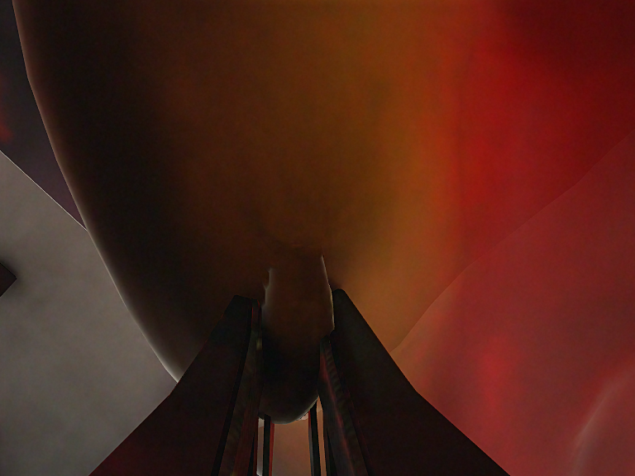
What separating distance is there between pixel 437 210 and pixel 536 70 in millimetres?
33

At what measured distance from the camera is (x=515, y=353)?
0.143 meters

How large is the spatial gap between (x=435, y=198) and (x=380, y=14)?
35mm

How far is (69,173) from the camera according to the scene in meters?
0.108

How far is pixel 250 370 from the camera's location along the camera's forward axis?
0.071 metres

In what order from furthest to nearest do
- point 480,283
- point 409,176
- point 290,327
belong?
1. point 480,283
2. point 409,176
3. point 290,327

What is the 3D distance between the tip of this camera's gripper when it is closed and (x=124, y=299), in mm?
37

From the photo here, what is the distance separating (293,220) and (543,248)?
0.066 meters

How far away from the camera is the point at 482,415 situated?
0.152 meters

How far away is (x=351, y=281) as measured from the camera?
0.328ft

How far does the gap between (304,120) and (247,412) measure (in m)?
0.048

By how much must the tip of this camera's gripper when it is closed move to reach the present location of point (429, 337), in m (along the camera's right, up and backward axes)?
(0.031, -0.009, -0.031)

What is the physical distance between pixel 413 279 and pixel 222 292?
0.039m

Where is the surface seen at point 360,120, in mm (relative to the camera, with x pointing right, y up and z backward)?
(7, 20, -98)

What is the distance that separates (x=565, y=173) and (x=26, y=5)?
10.8 cm

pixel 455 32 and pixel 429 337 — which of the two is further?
pixel 429 337

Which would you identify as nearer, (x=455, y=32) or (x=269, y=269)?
(x=269, y=269)

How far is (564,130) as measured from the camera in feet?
0.391

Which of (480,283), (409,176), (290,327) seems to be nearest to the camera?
(290,327)

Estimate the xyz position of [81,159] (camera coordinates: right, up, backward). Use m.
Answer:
(-0.043, 0.014, -0.104)

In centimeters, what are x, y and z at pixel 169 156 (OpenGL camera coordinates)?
(-2.4, 1.3, -9.4)

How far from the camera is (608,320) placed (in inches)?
5.71

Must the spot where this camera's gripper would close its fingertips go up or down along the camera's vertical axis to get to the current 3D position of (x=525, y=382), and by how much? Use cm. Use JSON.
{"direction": "down", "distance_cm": 2.3}

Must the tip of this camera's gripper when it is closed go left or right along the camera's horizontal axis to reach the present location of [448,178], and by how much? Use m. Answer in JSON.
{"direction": "right", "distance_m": 0.031}

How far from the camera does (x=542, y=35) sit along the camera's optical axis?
0.371 feet

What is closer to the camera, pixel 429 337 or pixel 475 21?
pixel 475 21

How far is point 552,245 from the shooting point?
0.126m
